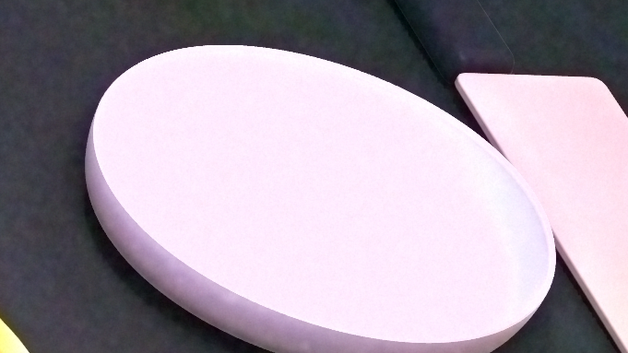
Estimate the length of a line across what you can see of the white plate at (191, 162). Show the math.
Real span ≈ 10.0 cm
Edge pixels: (92, 121), (542, 301)
Span in pixels = √((542 - 92)² + (301 - 121)²) = 485 px
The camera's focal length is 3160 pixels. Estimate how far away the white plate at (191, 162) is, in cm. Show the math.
Depth = focal length × real span / span in pixels = 3160 × 10.0 / 485 = 65.2 cm
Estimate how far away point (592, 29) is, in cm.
76.8
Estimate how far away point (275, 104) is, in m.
0.688
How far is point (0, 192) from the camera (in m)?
0.644
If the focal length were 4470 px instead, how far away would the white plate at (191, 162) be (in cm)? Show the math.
Depth = focal length × real span / span in pixels = 4470 × 10.0 / 485 = 92.2 cm
